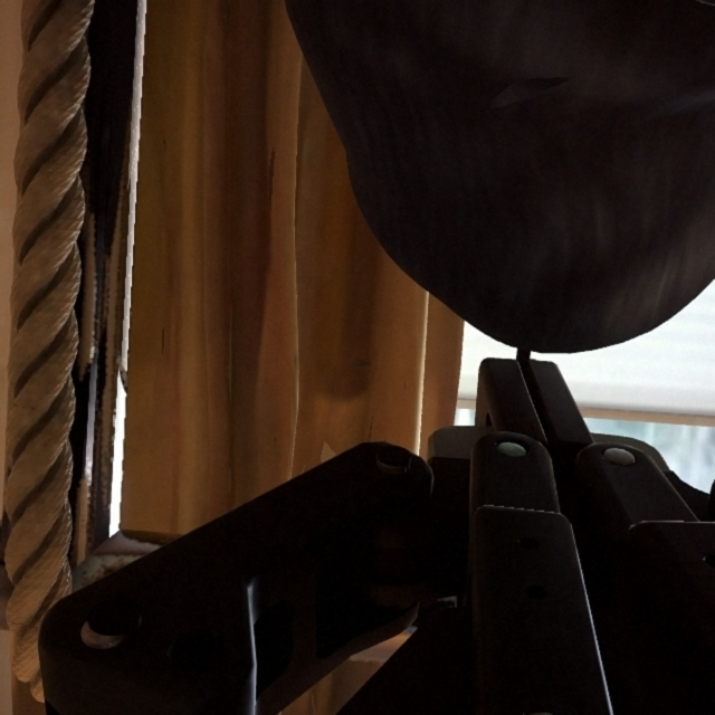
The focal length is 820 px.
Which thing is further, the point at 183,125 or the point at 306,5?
the point at 183,125

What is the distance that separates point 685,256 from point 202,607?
0.259 feet

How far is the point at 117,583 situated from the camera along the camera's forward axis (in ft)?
0.299

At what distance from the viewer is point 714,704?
8.2cm

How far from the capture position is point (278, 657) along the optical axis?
108 mm

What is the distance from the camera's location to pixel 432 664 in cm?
8.6

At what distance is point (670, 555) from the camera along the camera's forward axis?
9.4 cm

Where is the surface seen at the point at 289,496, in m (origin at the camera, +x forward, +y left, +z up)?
(0.109, 0.009, -0.018)

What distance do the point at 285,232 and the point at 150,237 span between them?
0.565 feet

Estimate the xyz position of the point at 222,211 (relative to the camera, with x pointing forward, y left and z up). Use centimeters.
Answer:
(98.1, 16.0, 17.3)

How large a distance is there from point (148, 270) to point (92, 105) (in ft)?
2.591

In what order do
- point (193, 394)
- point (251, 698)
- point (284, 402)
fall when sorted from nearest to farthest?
1. point (251, 698)
2. point (284, 402)
3. point (193, 394)

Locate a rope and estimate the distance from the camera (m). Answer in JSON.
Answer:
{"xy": [50, 216], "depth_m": 0.144}

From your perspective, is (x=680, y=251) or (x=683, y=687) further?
(x=680, y=251)

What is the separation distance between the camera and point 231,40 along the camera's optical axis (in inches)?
37.36

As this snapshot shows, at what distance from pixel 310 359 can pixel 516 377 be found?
86.2 centimetres

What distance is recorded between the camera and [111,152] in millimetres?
161

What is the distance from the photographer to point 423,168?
0.118m
